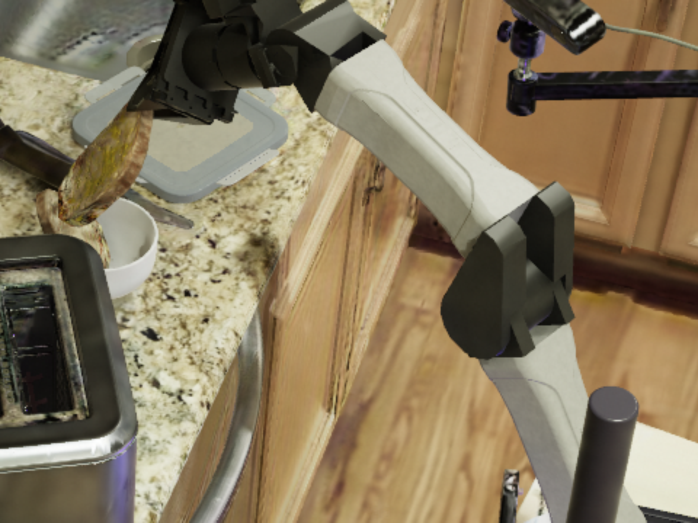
The point at [25, 64] and the point at [548, 5]: which of them is farther from the lens? Looks like the point at [25, 64].
Need depth of the point at [557, 103] from the camera. Give it in m. Maybe 3.27 m.
Does the point at [79, 96] or the point at [15, 458] sit farther from the camera? Farther: the point at [79, 96]
The point at [15, 458] to the point at [79, 96], how far, in m? About 0.71 m, straight-line.
How much farther into the scene does the point at [61, 74] lie than the point at [269, 57], in m? It's 0.56 m farther away.
